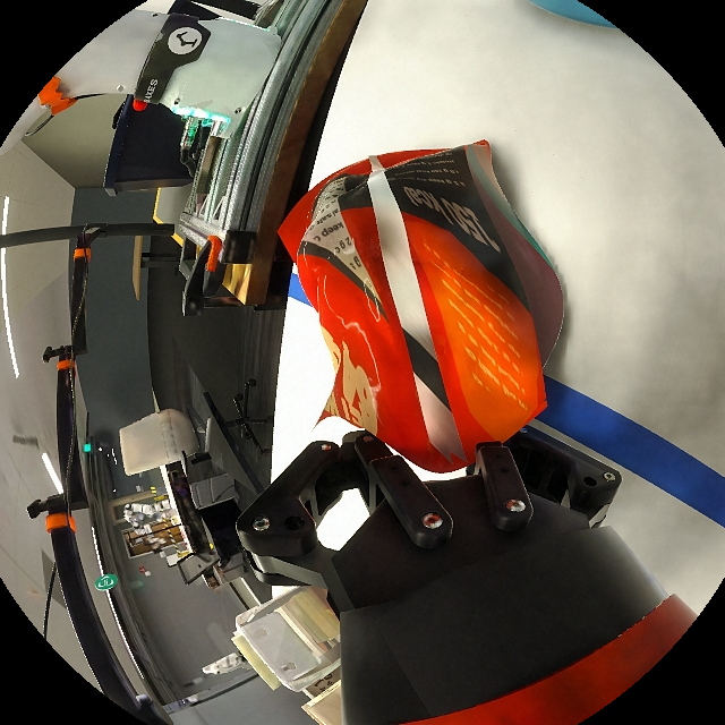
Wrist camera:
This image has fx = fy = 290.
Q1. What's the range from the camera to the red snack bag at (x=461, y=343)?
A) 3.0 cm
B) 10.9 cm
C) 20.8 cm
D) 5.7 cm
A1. B

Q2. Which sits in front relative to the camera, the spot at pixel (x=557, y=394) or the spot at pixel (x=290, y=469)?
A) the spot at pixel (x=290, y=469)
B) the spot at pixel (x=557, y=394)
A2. A

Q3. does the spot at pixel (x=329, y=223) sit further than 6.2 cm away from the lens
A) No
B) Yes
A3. B

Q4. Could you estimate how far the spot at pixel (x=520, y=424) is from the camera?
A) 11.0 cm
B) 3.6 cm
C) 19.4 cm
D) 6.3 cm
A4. A

